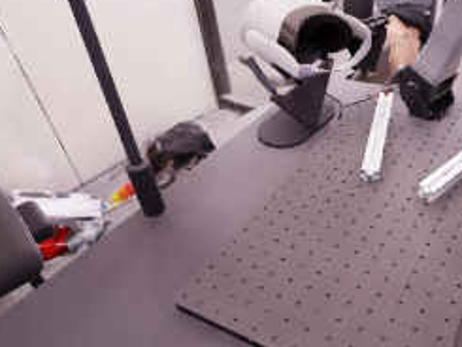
**Question:** To pick up the headset at pixel [268, 25], how wide is it across?
**Answer:** approx. 0.184 metres

**Question:** the silver aluminium profiles at pixel [445, 181] or the black stand at pixel [295, 129] nearer to camera
**Answer:** the silver aluminium profiles

